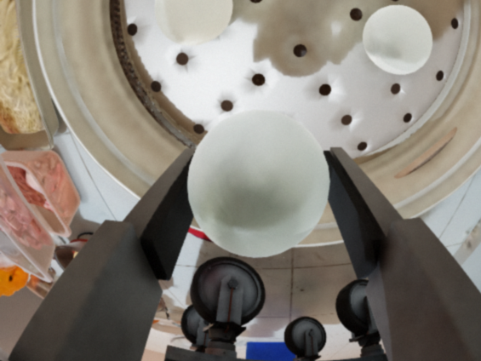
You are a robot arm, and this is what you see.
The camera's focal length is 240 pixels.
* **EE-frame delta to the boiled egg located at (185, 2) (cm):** left: 3.6 / up: 6.6 / forward: 3.8
